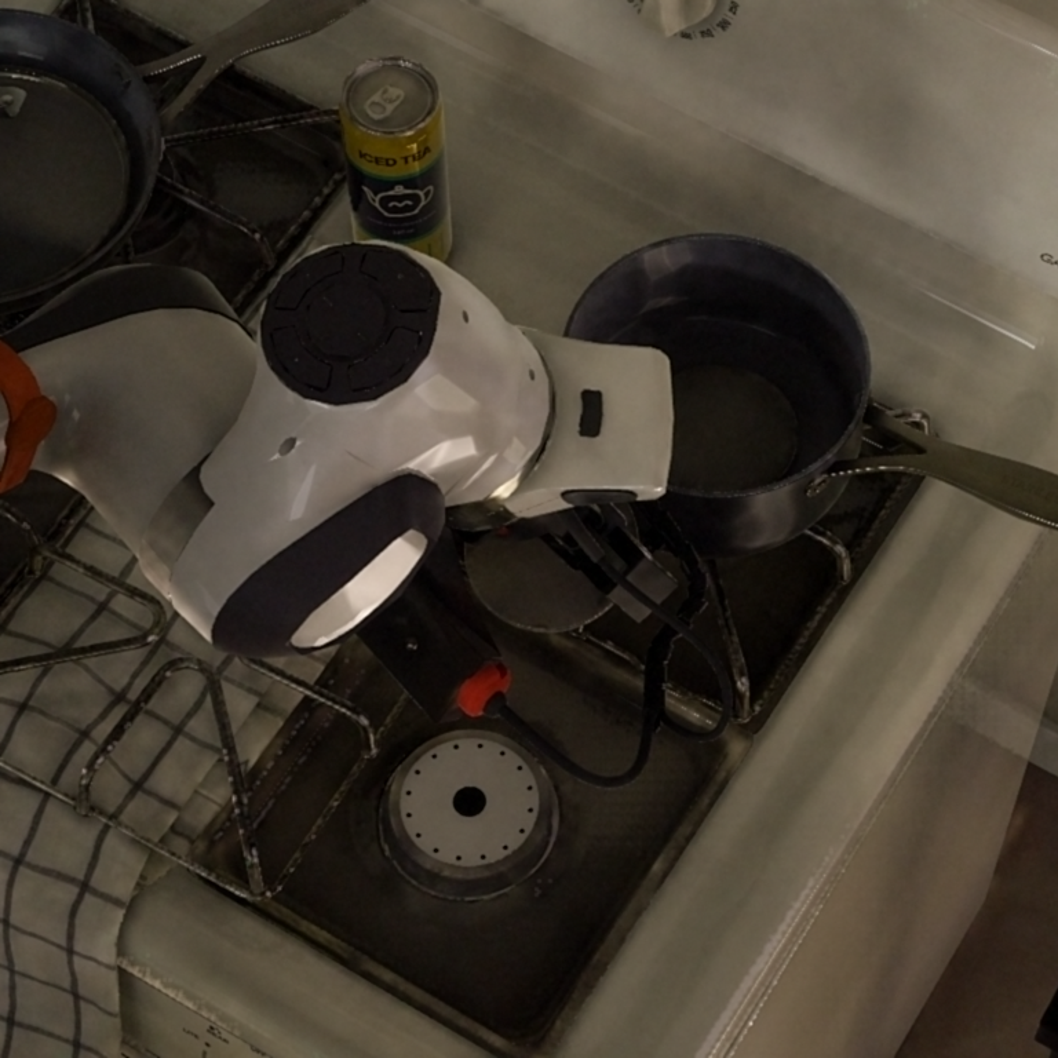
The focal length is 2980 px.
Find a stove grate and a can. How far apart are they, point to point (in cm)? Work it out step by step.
Stove grate: at (210, 207), depth ≈ 171.9 cm
Can: at (404, 127), depth ≈ 161.6 cm
Gap across the image ≈ 12.7 cm
Depth gap = 171.9 − 161.6 = 10.3 cm
Straight-line distance = √(gap across the image² + depth gap²) = √(12.7² + 10.3²) = 16.4 cm
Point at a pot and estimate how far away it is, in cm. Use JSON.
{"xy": [751, 323], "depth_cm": 167.9}
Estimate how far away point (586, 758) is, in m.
1.619
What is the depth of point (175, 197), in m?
1.763
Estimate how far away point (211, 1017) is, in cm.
154.0
